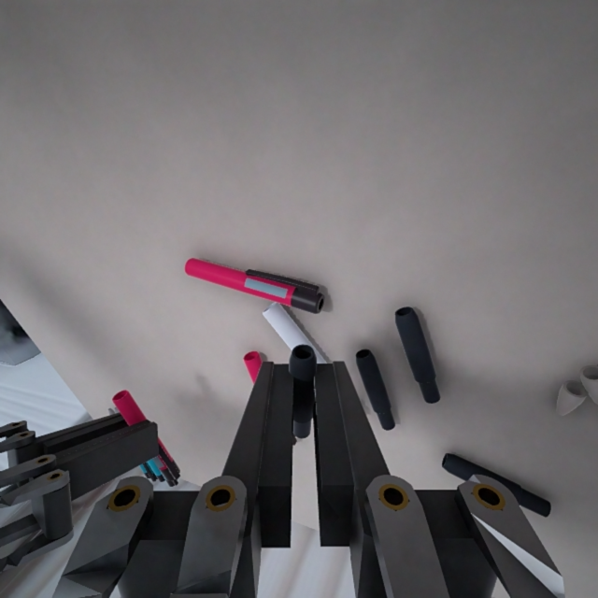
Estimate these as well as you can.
- Is the spot at <592, 384> set back farther from the camera than the black grip at <367, 360>? Reply YES or NO.
- NO.
- What's the difference between how far the spot at <284, 334> is and how far the spot at <505, 510> is from the camera? I need it in inches.
- 4 inches.
- does the spot at <49, 487> exceed 3 inches in distance from the camera
Reply YES or NO.
- YES.
- the depth at the pink writing instrument barrel at <299, 295>? I need it in inches.
- 6 inches.
- Please estimate how far the spot at <139, 522> lies from the black grip at <367, 360>. I need it in inches.
- 5 inches.
- The spot at <139, 522> vs the spot at <124, 465>, which is nearer the lens?
- The spot at <139, 522>.
- what's the real distance the pink writing instrument barrel at <299, 295> to the spot at <218, 498>
I need it in inches.
- 4 inches.
